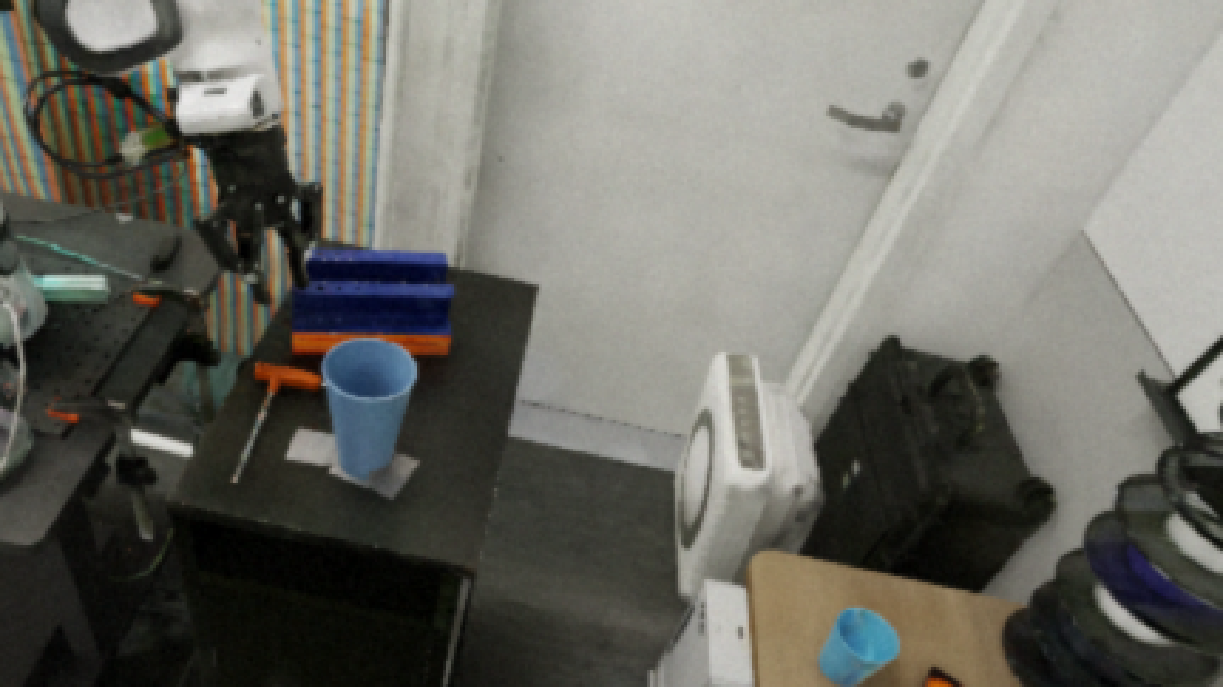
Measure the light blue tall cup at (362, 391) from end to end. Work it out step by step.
Physical size ≈ 13.9 cm
Edges: (340, 465), (379, 338)
Apparent size = sqrt((379 - 340)^2 + (465 - 338)^2) = 133 px
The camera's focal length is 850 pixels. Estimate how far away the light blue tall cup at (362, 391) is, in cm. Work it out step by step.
Distance = focal length * physical size / apparent size = 850 * 13.9 / 133 = 88.8 cm
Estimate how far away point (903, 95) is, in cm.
170.6
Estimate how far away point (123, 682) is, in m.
1.639
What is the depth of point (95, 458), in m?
0.988
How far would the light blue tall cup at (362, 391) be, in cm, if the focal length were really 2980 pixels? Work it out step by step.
Distance = focal length * physical size / apparent size = 2980 * 13.9 / 133 = 311.4 cm
